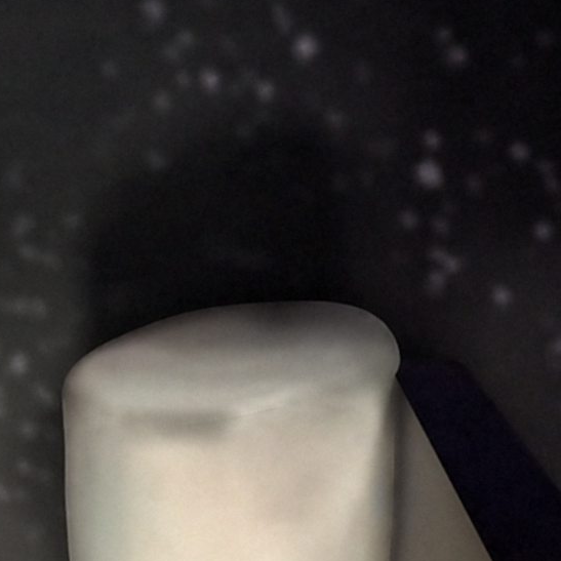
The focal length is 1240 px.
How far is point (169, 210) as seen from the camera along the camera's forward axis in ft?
0.35

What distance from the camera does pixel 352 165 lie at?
107 mm

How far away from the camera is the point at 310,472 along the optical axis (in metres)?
0.08

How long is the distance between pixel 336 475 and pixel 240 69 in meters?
0.04

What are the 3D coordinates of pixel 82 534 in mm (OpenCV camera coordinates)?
(-15, 19, 93)

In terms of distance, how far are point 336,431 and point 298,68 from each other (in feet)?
0.12

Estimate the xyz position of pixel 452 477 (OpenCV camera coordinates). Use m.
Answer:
(0.010, 0.011, 0.072)

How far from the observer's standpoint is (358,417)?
8.5 centimetres

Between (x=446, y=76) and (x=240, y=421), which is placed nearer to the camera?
(x=240, y=421)

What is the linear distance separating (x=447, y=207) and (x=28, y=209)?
0.119 ft

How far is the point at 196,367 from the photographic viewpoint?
94 mm

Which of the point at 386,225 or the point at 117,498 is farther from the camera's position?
the point at 386,225

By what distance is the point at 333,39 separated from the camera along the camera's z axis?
10.4 cm

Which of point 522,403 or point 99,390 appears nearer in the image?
point 99,390

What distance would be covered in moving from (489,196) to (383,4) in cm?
1.9

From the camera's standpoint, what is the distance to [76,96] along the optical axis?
104 mm

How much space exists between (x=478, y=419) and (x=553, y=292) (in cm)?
3.2

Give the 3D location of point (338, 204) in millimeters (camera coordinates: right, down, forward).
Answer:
(5, -7, 108)

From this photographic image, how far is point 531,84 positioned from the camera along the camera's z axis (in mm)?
106

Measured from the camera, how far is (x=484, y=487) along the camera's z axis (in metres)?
0.07
